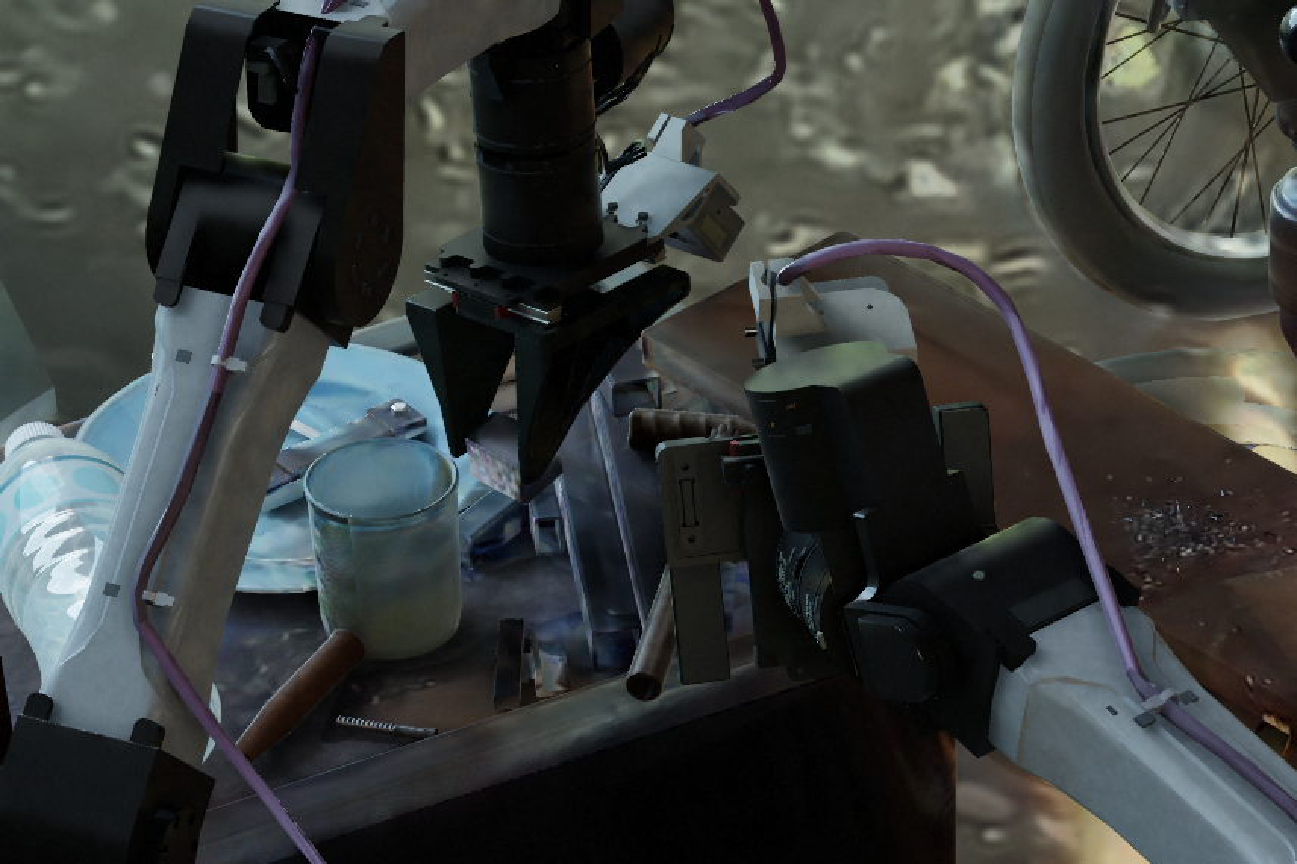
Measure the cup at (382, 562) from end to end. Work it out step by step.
Real span ≈ 10.6 cm
Edge pixels: (380, 438), (385, 660)
Apparent span = √((385 − 380)² + (660 − 438)²) = 222 px
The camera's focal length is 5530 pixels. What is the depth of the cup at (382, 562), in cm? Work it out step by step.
Distance from the camera = focal length × real span ÷ apparent span = 5530 × 10.6 ÷ 222 = 264.0 cm
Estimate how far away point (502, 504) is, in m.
2.687
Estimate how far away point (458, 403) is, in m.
2.629
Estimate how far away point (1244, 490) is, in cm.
245.6
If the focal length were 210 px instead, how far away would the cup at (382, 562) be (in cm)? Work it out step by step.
Distance from the camera = focal length × real span ÷ apparent span = 210 × 10.6 ÷ 222 = 10.0 cm
